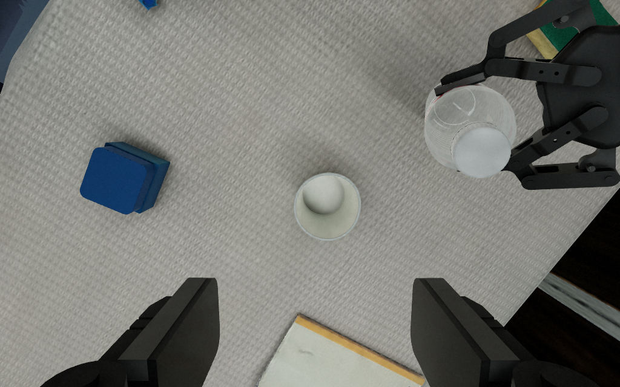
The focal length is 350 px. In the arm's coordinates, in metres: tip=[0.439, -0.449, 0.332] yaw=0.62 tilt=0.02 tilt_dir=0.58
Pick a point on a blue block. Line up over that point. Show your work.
Blue block: at (135, 186)
Going straight down, the gripper lands at: (304, 170)
Error right in the picture: about -0.182 m
Error up in the picture: about -0.010 m
Picture right, in the arm's axes = (cos(yaw), sin(yaw)) = (cos(0.62), sin(0.62)) = (0.814, 0.581)
Picture up, in the arm's axes = (-sin(yaw), cos(yaw)) = (-0.581, 0.814)
Move = error right * picture right + error up * picture up = -0.182 * (0.814, 0.581) + (-0.010) * (-0.581, 0.814) = (-0.142, -0.114) m
Goal = tip + move = (0.439, -0.449) + (-0.142, -0.114) = (0.297, -0.563) m
Distance to move = sqrt((-0.142)^2 + (-0.114)^2) = 0.182 m
Lined up already (within 0.02 m)? 0.182 >= 0.02, so no
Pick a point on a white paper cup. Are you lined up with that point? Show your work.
White paper cup: at (336, 208)
Going straight down, the gripper lands at: (304, 170)
Error right in the picture: about 0.041 m
Error up in the picture: about -0.046 m
Picture right, in the arm's axes = (cos(yaw), sin(yaw)) = (cos(0.62), sin(0.62)) = (0.814, 0.581)
Picture up, in the arm's axes = (-sin(yaw), cos(yaw)) = (-0.581, 0.814)
Move = error right * picture right + error up * picture up = 0.041 * (0.814, 0.581) + (-0.046) * (-0.581, 0.814) = (0.060, -0.014) m
Goal = tip + move = (0.439, -0.449) + (0.060, -0.014) = (0.499, -0.463) m
Distance to move = sqrt(0.060^2 + (-0.014)^2) = 0.062 m
Lined up (within 0.02 m)? 0.062 >= 0.02, so no
